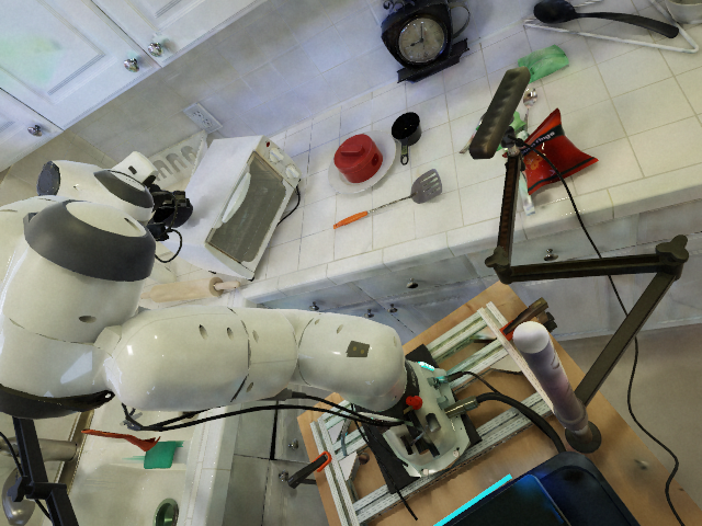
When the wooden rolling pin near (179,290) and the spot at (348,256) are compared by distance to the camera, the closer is the spot at (348,256).
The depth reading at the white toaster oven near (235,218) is 42.2 inches.
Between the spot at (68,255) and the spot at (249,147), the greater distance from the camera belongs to the spot at (249,147).
